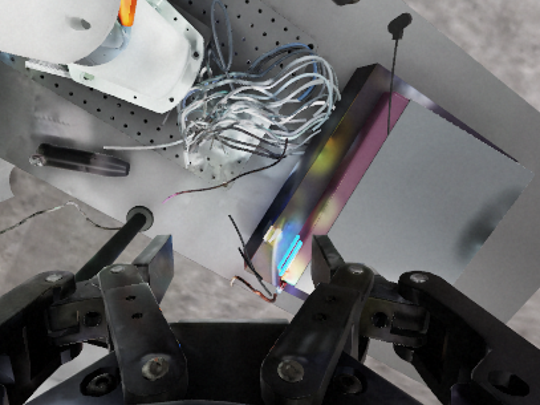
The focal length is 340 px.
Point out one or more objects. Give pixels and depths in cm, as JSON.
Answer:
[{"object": "black cylinder", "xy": [45, 152], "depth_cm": 55.8}]

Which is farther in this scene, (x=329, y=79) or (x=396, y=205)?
(x=329, y=79)

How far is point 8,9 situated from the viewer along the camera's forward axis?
0.171 meters

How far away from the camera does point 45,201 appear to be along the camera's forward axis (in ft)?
4.553

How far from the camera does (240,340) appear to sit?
82 millimetres

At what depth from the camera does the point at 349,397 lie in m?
0.067

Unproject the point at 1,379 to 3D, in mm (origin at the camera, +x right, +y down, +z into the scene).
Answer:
(-70, 46, 85)

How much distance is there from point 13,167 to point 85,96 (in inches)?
42.03

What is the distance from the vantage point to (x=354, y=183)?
530 millimetres

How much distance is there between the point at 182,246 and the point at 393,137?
43.3cm

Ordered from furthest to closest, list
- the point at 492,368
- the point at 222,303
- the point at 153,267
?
the point at 222,303
the point at 153,267
the point at 492,368

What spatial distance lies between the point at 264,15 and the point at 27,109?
0.440 meters

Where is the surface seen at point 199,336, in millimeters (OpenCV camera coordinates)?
(-17, 33, 83)

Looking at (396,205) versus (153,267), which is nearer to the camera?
(153,267)

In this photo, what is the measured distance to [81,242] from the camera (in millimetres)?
1458

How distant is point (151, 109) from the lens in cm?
53.5

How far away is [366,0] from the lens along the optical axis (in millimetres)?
580

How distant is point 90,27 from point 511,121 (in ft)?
2.409
